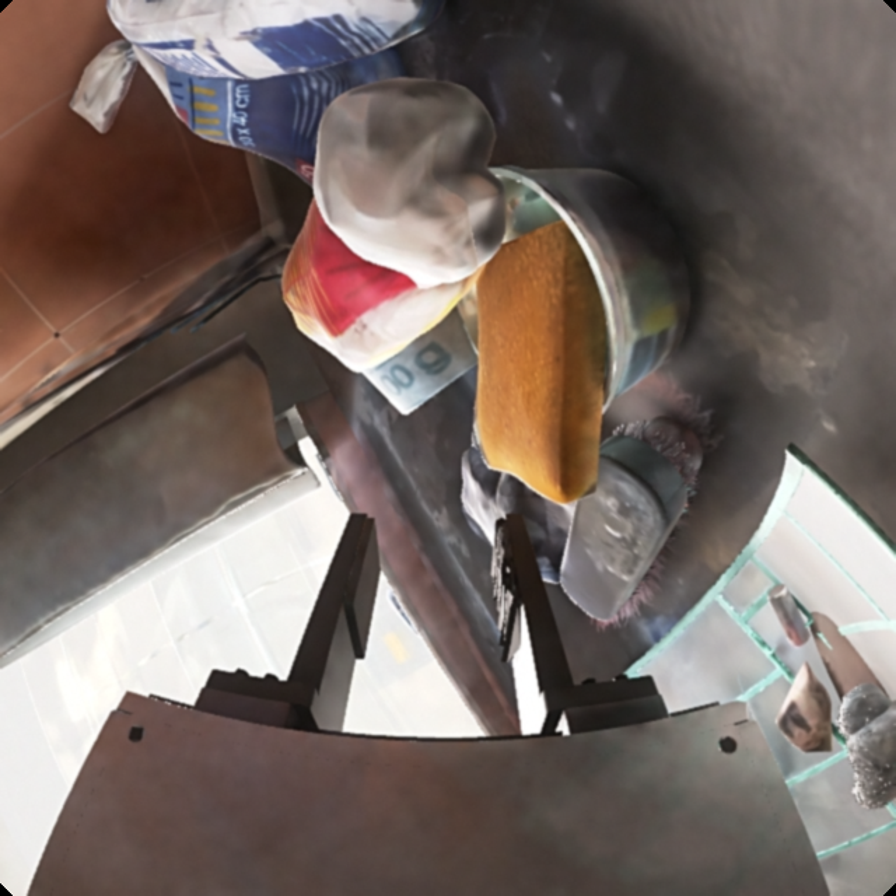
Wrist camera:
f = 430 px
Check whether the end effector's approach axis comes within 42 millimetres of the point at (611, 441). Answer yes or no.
No

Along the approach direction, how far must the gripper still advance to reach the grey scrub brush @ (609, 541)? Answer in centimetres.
Something like 5.4 centimetres.

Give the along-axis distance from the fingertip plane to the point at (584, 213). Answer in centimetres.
About 2.5 centimetres, forward only.

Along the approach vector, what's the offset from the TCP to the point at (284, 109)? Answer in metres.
Approximately 0.191 metres.

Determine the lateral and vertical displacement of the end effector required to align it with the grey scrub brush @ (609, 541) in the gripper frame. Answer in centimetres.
Move 9.6 centimetres to the right and 4.1 centimetres down.

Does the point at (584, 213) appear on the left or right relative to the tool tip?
Easy: right.

